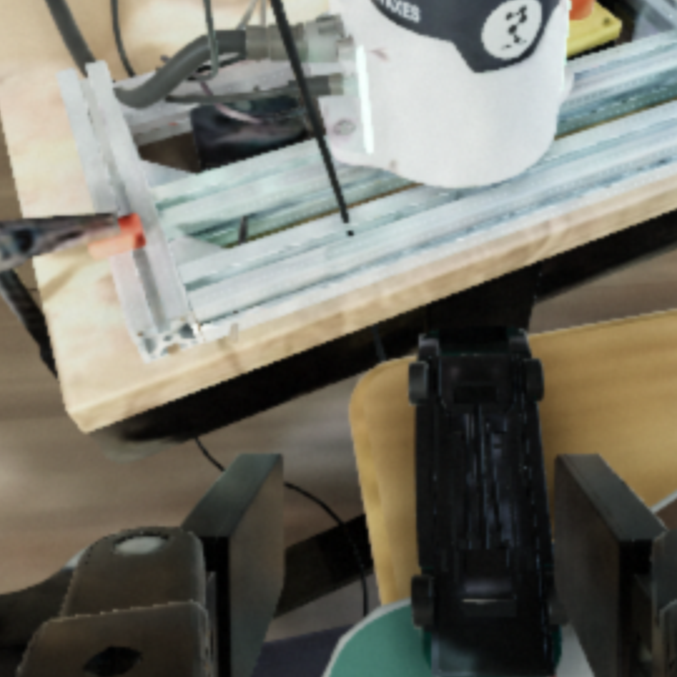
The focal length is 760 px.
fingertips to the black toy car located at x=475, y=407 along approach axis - 3.0 centimeters.
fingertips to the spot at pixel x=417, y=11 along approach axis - 31.0 centimeters.
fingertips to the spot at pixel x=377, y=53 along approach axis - 34.3 centimeters.
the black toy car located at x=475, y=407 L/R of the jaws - Right.
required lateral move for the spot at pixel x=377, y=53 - Left.
